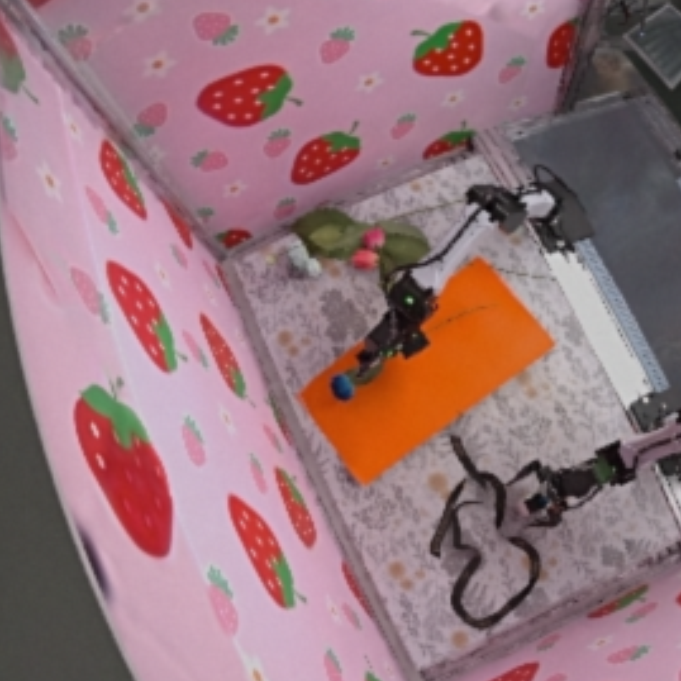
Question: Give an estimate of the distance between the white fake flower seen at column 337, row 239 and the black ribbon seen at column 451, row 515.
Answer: 71 centimeters

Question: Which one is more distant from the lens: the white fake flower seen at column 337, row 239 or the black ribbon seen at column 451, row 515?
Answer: The white fake flower

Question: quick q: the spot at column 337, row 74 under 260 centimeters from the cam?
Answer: Yep

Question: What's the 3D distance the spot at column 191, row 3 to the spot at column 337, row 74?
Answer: 37 centimeters

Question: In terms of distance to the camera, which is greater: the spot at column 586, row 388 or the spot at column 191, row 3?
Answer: The spot at column 586, row 388

